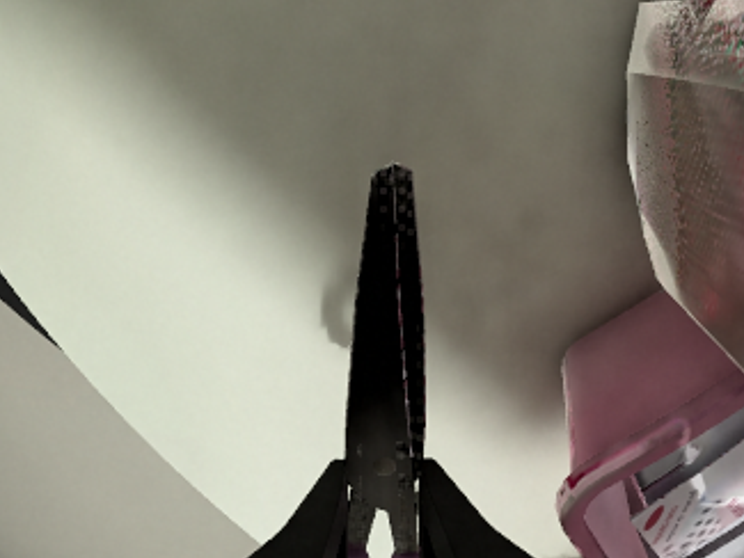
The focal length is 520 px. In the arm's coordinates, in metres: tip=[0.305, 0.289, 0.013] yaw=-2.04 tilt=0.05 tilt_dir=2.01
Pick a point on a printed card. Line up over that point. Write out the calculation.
Printed card: pixel (701, 497)
Spot straight below the gripper: (386, 298)
Gap right in the picture ≈ 0.104 m
Gap up in the picture ≈ -0.039 m
Picture right, in the arm's axes = (cos(yaw), sin(yaw)) = (cos(-2.04), sin(-2.04)) = (-0.452, -0.892)
Picture up, in the arm's axes = (-sin(yaw), cos(yaw)) = (0.892, -0.452)
Move = gap right × picture right + gap up × picture up = 0.104 × (-0.452, -0.892) + (-0.039) × (0.892, -0.452) = (-0.082, -0.075) m
New position = tip + move = (0.305, 0.289) + (-0.082, -0.075) = (0.223, 0.214) m
Distance to move = √((-0.082)² + (-0.075)²) = 0.111 m
Lined up before the move (within 0.02 m)? 0.111 ≥ 0.02, so no
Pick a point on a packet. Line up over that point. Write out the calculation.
Packet: pixel (735, 131)
Spot straight below the gripper: (386, 298)
Gap right in the picture ≈ 0.086 m
Gap up in the picture ≈ 0.073 m
Picture right, in the arm's axes = (cos(yaw), sin(yaw)) = (cos(-2.04), sin(-2.04)) = (-0.452, -0.892)
Picture up, in the arm's axes = (-sin(yaw), cos(yaw)) = (0.892, -0.452)
Move = gap right × picture right + gap up × picture up = 0.086 × (-0.452, -0.892) + 0.073 × (0.892, -0.452) = (0.026, -0.110) m
New position = tip + move = (0.305, 0.289) + (0.026, -0.110) = (0.331, 0.179) m
Distance to move = √(0.026² + (-0.110)²) = 0.113 m
Lined up before the move (within 0.02 m)? 0.113 ≥ 0.02, so no
